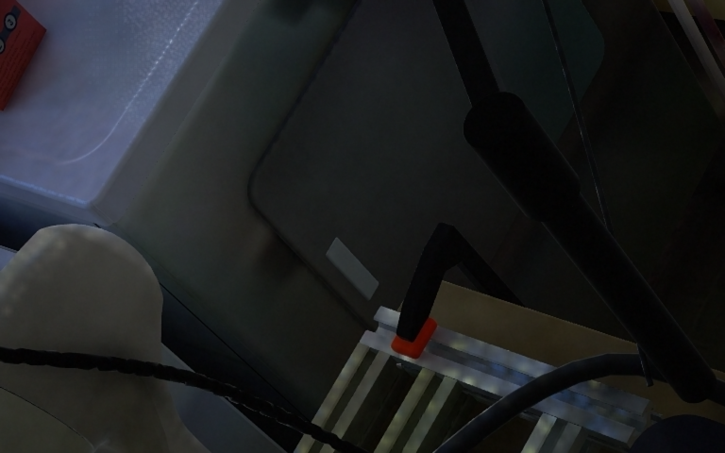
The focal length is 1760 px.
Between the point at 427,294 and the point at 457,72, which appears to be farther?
the point at 457,72

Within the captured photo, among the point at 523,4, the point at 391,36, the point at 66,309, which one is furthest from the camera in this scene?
the point at 523,4

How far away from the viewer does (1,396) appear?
1.055 metres

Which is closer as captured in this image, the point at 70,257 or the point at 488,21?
the point at 70,257

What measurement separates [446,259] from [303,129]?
1.440ft

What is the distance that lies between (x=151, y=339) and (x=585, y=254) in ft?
0.918

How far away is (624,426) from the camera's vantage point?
1285 millimetres

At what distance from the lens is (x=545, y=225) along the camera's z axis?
1.075m

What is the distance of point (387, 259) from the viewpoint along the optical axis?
1966mm

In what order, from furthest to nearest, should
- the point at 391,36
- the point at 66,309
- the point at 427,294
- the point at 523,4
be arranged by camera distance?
the point at 523,4
the point at 391,36
the point at 427,294
the point at 66,309

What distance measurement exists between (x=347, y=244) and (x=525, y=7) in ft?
1.231

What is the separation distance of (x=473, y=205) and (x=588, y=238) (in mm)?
980

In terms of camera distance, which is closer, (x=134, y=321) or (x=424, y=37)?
(x=134, y=321)

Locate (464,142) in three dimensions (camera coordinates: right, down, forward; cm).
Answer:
(11.8, -9.7, 202.6)

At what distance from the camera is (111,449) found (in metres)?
1.140

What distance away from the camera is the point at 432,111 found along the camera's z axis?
1971 mm

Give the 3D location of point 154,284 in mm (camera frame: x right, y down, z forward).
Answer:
(-132, 37, 1121)

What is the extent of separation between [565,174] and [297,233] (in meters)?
0.827

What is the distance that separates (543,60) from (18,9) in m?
0.647

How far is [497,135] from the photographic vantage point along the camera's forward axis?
3.287 feet

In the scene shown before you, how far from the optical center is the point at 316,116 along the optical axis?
1831 mm

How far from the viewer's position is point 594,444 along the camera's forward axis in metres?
1.320

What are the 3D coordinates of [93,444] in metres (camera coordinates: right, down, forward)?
(-0.167, 0.136, 1.097)
